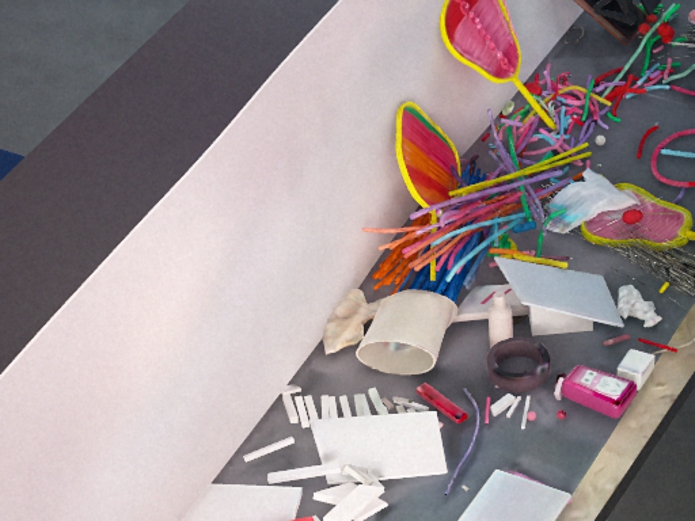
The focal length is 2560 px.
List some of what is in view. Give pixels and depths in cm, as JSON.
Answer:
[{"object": "cream hollow cylinder", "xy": [386, 348], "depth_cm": 380.0}, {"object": "white board", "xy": [411, 437], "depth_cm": 363.7}, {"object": "pale rectangular board", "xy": [542, 284], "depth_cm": 378.8}, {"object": "dark tape roll", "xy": [508, 352], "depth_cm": 376.7}, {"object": "white glue bottle", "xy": [502, 323], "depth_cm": 374.3}]

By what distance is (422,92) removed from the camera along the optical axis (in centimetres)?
403.8

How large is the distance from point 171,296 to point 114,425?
7.92 inches

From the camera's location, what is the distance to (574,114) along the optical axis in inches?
166.73

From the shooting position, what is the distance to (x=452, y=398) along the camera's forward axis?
371.8 cm

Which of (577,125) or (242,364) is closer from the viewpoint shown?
(242,364)

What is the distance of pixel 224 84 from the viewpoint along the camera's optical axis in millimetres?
4377

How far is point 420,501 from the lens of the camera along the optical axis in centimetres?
355.8

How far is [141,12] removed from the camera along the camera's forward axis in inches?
231.62

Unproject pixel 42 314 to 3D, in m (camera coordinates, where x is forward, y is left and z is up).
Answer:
(3.935, 0.469, -0.083)

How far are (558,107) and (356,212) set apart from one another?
20.76 inches

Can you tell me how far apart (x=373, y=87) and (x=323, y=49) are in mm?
160

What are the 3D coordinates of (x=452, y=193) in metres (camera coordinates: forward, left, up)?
(3.968, -0.163, 0.104)

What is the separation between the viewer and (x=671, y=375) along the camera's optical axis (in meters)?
3.720

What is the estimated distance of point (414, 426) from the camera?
365.1cm

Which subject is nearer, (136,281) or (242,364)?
(136,281)

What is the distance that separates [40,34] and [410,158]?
208.6 cm

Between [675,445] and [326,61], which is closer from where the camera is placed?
[326,61]
